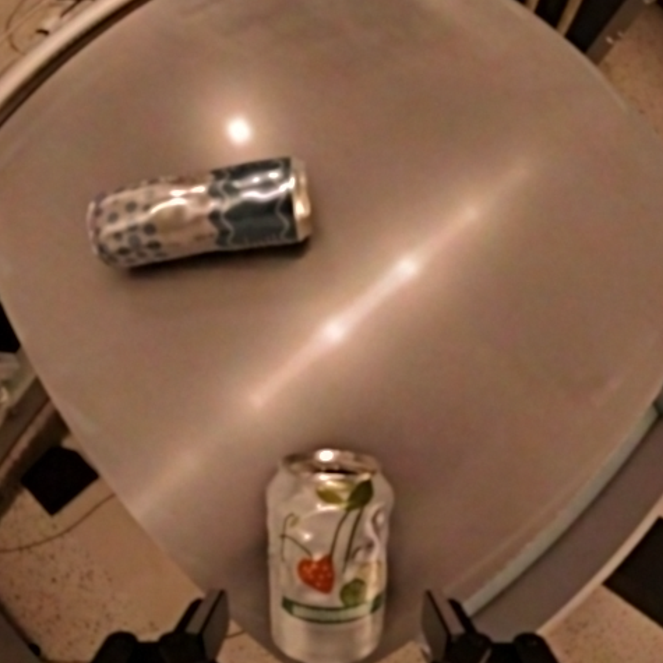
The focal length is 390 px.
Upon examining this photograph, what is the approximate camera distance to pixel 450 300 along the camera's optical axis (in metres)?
0.244

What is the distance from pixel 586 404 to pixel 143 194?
1.063ft

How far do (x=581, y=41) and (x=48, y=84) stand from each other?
136.2 centimetres

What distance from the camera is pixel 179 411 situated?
23.3cm

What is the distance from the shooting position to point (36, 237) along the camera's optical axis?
25.0 centimetres

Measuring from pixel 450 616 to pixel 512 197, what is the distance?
26.7 cm

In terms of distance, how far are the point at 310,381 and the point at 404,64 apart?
0.270 m

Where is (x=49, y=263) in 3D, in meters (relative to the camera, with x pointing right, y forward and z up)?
(-0.221, 0.247, 0.059)

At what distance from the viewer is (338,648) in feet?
0.500

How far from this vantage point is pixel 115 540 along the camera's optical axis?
1.003 meters

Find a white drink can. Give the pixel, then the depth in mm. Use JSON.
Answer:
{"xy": [334, 599], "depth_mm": 157}

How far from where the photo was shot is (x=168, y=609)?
973 mm

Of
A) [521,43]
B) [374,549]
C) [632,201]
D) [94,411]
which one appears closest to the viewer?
[374,549]

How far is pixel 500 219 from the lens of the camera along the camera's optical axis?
0.828 ft

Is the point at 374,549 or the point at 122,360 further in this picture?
the point at 122,360

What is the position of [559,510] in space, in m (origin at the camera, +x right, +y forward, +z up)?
(0.166, 0.225, -0.126)

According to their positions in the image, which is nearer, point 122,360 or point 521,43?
point 122,360

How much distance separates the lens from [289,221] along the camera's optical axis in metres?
0.206
